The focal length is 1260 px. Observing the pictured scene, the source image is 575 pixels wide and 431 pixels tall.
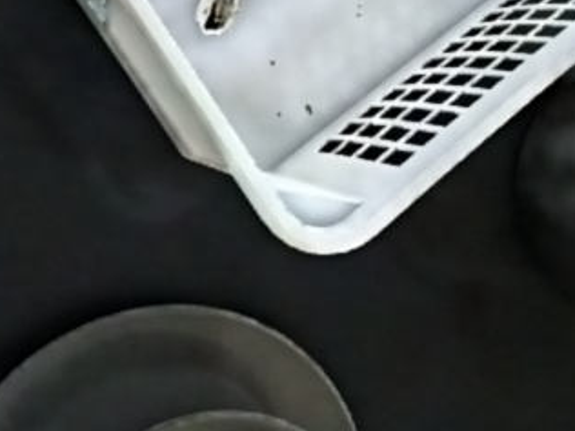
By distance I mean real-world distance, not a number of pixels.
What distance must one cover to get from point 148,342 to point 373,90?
0.546 feet

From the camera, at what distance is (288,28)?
611mm

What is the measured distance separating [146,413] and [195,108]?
0.580 ft

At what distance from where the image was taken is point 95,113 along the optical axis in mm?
578

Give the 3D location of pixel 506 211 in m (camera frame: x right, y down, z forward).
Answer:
(0.117, -0.002, 0.669)

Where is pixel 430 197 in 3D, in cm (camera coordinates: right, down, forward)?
(7.4, -0.9, 65.0)

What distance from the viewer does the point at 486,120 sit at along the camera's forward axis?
525 millimetres

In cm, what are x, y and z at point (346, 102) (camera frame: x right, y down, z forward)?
(2.9, -5.6, 62.6)

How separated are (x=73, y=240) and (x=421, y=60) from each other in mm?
190

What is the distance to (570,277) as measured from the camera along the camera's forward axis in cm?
65.8

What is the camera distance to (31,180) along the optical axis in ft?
1.865

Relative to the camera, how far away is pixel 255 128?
0.607 metres

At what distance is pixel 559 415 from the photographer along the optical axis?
2.265ft

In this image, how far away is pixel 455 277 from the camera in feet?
2.161

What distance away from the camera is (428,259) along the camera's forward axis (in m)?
0.651
